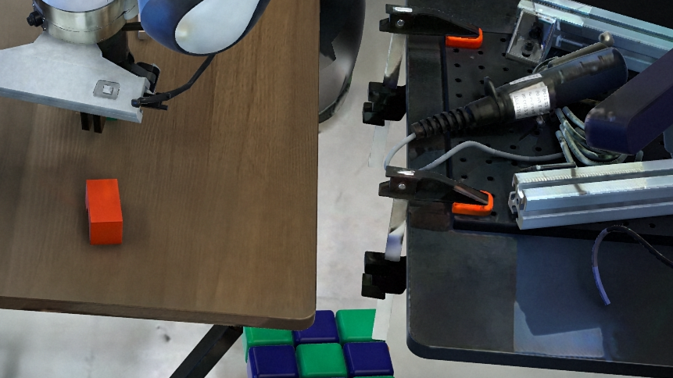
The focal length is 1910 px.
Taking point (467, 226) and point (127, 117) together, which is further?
point (467, 226)

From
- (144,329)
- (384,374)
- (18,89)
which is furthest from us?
(144,329)

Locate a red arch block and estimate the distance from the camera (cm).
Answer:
(104, 227), 175.9 cm

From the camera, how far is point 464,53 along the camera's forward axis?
6.554 ft

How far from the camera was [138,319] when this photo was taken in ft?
8.811

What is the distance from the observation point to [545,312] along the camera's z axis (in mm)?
1734

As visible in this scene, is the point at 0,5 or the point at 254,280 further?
the point at 0,5

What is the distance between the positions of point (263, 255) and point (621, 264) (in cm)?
33.5

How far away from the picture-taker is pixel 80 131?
189.2 centimetres

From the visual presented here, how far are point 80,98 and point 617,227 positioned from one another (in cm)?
49.1

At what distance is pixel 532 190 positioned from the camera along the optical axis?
177.8 centimetres

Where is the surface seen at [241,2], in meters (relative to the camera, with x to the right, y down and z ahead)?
(-0.077, -0.150, 1.540)

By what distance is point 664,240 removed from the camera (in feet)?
5.948

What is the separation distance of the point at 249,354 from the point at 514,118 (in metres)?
0.702

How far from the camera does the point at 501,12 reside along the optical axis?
6.825 ft

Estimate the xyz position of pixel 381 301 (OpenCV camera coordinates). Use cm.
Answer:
(4.4, 11.1, 189.4)

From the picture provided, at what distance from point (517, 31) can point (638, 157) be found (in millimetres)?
214

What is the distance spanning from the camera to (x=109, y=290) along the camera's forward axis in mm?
1730
